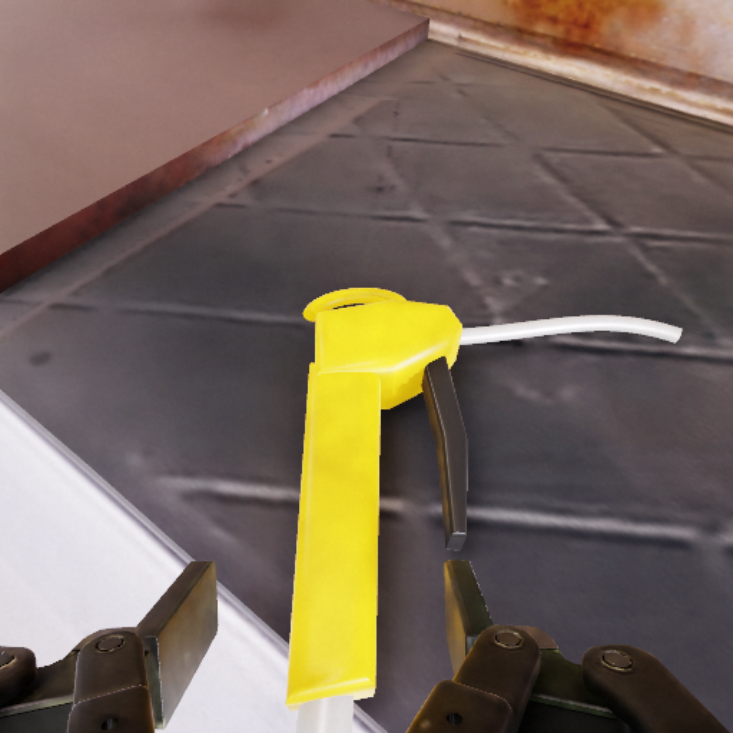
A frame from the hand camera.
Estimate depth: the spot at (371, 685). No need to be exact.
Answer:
Roughly 14 centimeters from the viewpoint.
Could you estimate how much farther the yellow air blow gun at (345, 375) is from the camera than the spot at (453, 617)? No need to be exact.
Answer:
I'd say 7 centimeters.
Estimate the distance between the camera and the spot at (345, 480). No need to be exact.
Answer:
The spot at (345, 480) sits about 18 centimeters away.
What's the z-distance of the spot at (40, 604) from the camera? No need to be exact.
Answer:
24 centimeters.
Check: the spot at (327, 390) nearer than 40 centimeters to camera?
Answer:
Yes.
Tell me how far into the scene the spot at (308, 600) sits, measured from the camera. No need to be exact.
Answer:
Somewhere near 15 centimeters.
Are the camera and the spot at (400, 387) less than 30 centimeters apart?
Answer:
Yes.
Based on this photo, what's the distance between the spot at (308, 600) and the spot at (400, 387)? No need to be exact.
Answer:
Around 9 centimeters.
